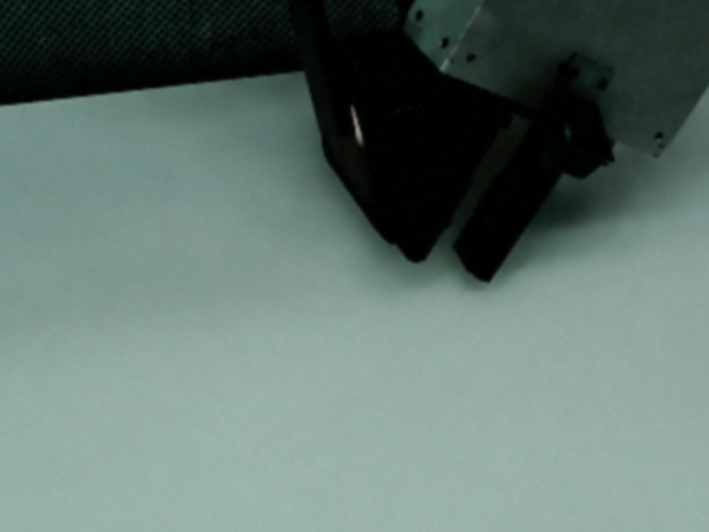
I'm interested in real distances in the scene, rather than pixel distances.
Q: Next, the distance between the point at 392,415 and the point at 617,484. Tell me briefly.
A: 0.11 m
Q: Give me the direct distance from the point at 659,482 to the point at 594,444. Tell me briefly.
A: Looks like 0.03 m.
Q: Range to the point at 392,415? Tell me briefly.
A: Estimated at 0.65 m.
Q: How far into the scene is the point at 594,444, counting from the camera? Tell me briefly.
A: The point at 594,444 sits about 0.65 m away.
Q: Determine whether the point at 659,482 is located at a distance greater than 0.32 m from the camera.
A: Yes
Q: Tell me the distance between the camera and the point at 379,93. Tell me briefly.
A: 0.68 m or so.
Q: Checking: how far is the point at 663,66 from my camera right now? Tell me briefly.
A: I'd say 0.65 m.
